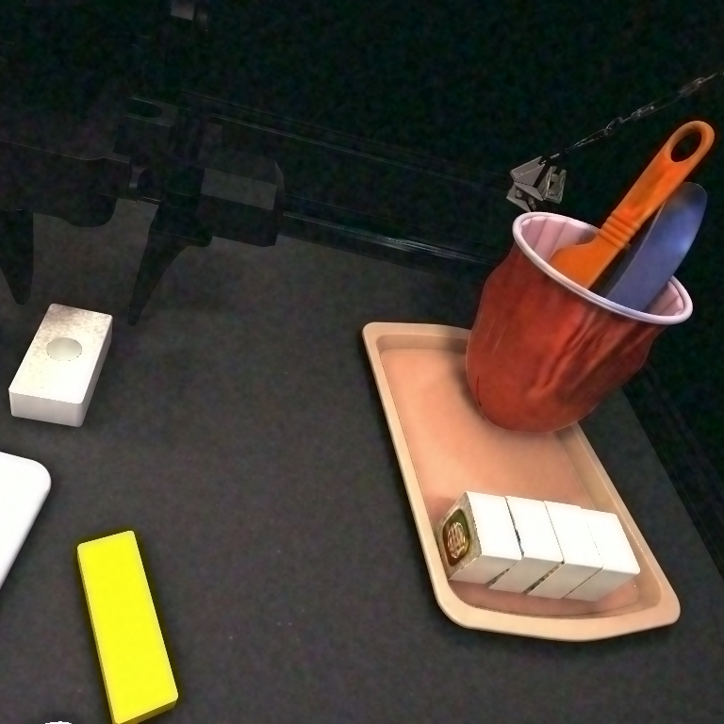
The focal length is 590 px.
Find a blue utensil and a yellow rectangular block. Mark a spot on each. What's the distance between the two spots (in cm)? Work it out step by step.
Blue utensil: pixel (684, 208), depth ≈ 33.3 cm
Yellow rectangular block: pixel (131, 645), depth ≈ 23.8 cm
Offset across the image ≈ 34.9 cm
Depth offset = 33.3 − 23.8 = 9.5 cm
Distance = √(offset across the image² + depth offset²) = √(34.9² + 9.5²) = 36.2 cm
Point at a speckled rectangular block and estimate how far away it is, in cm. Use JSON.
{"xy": [77, 361], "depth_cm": 31.9}
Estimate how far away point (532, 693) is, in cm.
27.7
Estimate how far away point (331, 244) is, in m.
0.513
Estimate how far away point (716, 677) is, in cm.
30.8
